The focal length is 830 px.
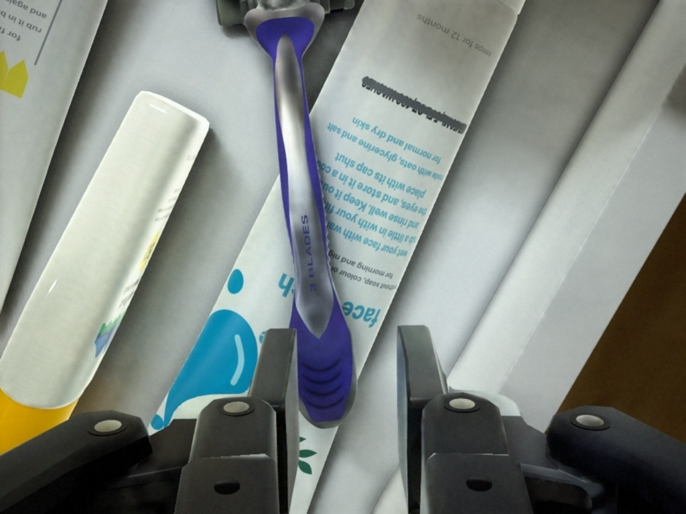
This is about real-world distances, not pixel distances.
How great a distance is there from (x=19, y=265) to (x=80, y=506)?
149mm

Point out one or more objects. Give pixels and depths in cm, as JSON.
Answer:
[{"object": "white bottle", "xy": [63, 361], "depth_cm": 21.4}, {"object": "razor", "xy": [286, 35], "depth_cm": 21.8}]

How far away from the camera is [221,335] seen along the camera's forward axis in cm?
23.3

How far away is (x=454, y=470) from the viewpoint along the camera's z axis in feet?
0.333

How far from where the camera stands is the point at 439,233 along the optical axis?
0.251 meters

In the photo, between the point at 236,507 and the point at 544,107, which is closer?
the point at 236,507

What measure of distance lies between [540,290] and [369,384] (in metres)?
0.069

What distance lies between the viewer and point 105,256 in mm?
211

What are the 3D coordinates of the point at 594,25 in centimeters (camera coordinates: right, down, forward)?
(7.3, -6.8, 24.1)

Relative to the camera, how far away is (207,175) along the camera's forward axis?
248 mm

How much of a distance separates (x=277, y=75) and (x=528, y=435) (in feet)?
0.395

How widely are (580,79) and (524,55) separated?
18 millimetres

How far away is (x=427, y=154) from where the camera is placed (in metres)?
0.216

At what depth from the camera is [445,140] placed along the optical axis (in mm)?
217

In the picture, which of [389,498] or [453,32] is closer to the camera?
[453,32]

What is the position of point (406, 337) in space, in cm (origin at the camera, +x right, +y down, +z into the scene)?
(1.2, 1.6, 16.2)

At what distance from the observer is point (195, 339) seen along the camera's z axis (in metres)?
0.256

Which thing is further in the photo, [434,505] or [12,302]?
[12,302]
